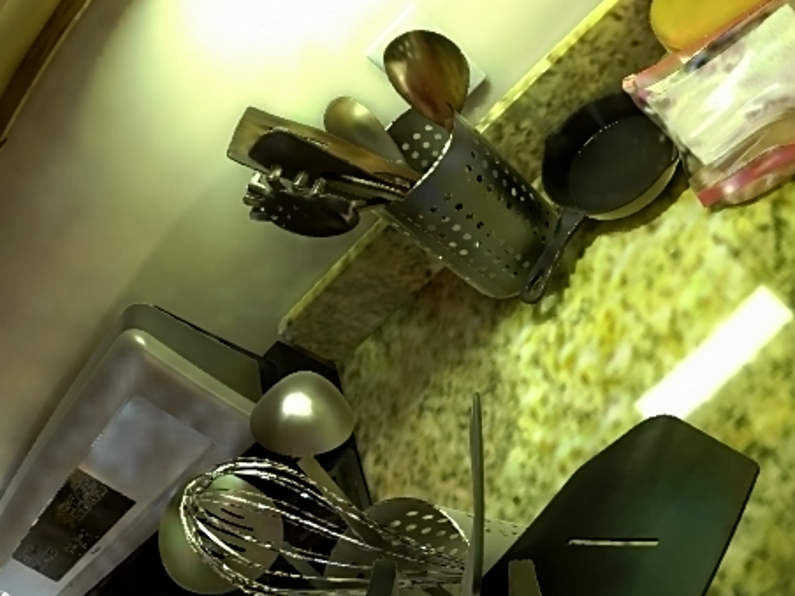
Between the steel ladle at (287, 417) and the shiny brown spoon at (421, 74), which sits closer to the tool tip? closer: the steel ladle
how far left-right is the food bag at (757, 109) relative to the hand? About 25.0 cm to the right, I think.
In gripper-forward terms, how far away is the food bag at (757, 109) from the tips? Approx. 23.5 cm.
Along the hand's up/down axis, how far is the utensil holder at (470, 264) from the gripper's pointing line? About 12.0 cm up.
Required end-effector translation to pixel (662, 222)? Move 19.2 cm to the right, 15.6 cm up and 33.1 cm forward.
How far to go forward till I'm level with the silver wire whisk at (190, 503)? Approximately 11.6 cm.
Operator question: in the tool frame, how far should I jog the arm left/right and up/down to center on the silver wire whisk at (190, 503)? To line the gripper up with the silver wire whisk at (190, 503) in its own frame, it should move 14.9 cm to the left and 2.9 cm down.
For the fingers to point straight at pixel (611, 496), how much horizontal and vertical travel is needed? Approximately 7.0 cm to the right and 0.1 cm up.
